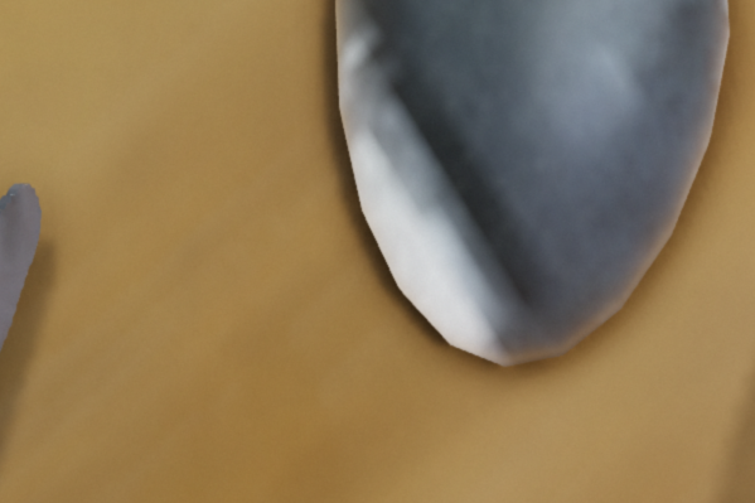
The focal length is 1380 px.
1. How far does the point at x=542, y=1 lie from the point of view of this shot?
A: 6 centimeters
B: 23 centimeters
C: 3 centimeters
D: 12 centimeters
D
2. Say how far the tool tip is from the point at x=182, y=140.
A: 5 centimeters
B: 3 centimeters
C: 7 centimeters
A
